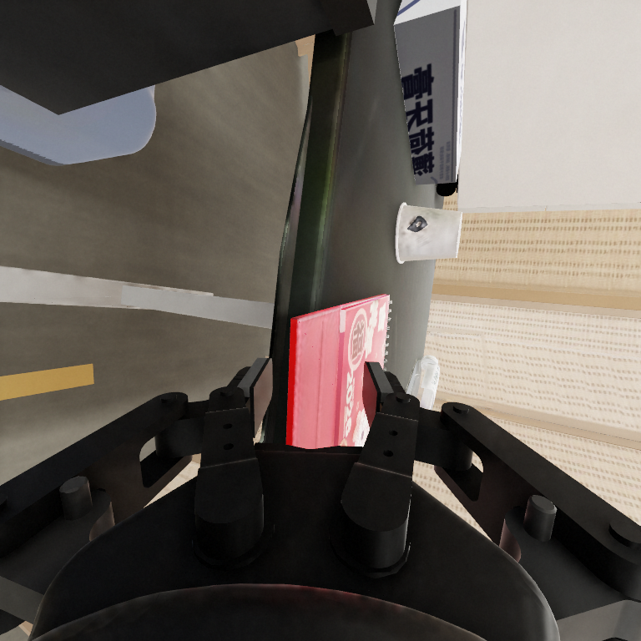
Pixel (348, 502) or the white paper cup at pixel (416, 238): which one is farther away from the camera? The white paper cup at pixel (416, 238).
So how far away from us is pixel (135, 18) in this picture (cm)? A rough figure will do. About 21 cm.
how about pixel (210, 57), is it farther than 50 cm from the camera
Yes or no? No.
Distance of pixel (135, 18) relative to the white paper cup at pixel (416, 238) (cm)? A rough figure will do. About 31 cm.
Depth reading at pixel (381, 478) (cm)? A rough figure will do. About 6 cm.
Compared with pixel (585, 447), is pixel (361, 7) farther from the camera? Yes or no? No.
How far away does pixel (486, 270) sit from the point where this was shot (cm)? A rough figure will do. About 116 cm.
